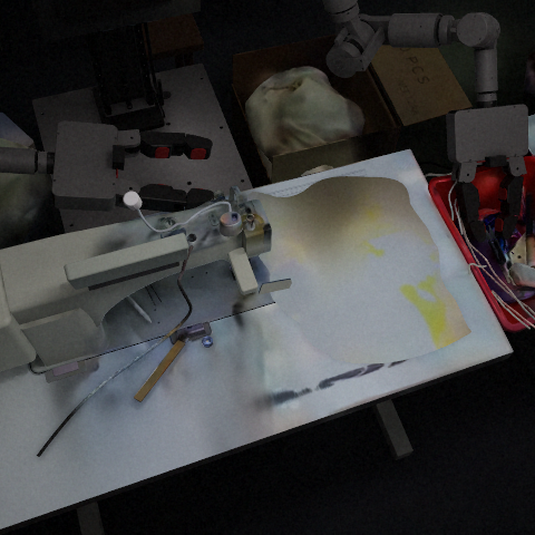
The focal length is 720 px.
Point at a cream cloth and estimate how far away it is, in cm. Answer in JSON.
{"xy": [350, 246], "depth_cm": 152.3}
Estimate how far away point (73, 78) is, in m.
2.672
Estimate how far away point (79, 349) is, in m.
1.352
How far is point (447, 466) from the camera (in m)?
2.085
